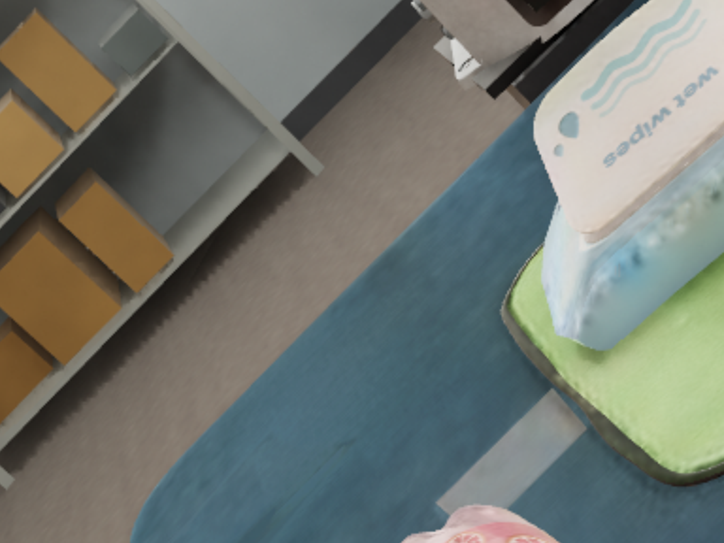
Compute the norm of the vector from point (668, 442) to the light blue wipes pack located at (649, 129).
0.158 meters
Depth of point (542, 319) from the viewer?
0.801 meters
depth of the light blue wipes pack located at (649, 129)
0.731 meters
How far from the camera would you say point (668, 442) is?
0.636 meters
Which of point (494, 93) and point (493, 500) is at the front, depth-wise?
Point (493, 500)
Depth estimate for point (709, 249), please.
0.714 meters
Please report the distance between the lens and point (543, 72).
1.124 meters
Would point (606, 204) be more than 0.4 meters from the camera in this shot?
Yes
